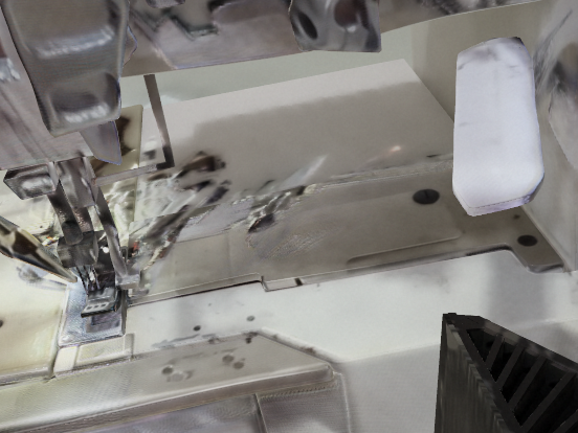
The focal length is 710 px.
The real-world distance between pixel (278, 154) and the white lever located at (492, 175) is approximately 25.2 centimetres.
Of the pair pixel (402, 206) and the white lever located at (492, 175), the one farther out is pixel (402, 206).
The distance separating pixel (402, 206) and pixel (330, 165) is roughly 6.4 centimetres.
